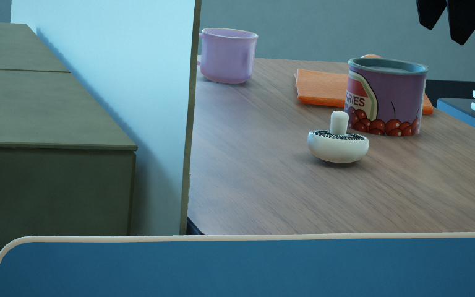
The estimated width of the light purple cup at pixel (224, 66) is 0.05 m.
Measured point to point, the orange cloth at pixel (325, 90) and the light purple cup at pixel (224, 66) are 0.10 m apart.
